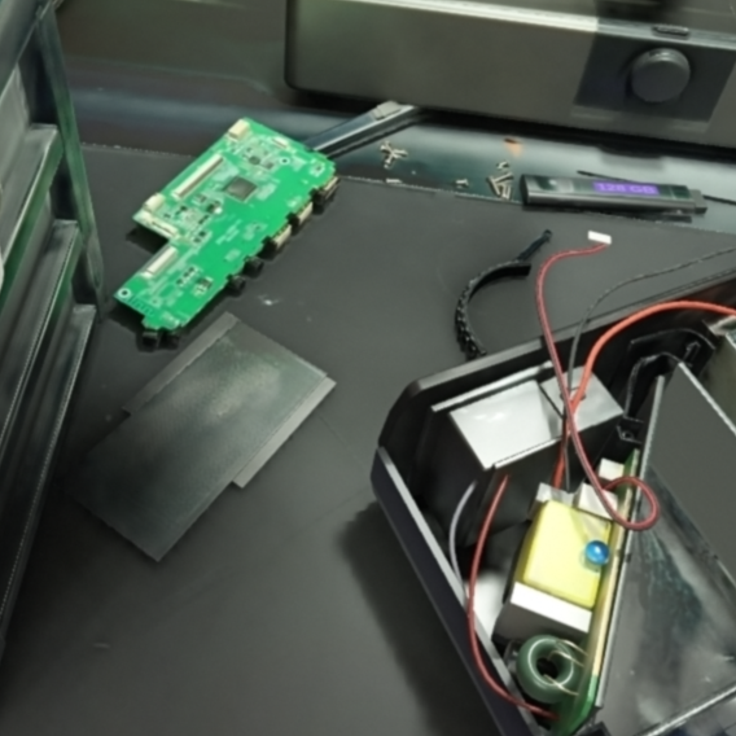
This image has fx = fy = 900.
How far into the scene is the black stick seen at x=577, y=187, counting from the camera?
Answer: Its depth is about 0.436 m.
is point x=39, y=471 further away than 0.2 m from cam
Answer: Yep
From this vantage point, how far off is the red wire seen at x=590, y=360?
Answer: I'd say 0.283 m.
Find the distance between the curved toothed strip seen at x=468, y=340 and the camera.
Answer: 0.374 m or so.
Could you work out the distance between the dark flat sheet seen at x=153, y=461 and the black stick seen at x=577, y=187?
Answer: Somewhere around 0.243 m.
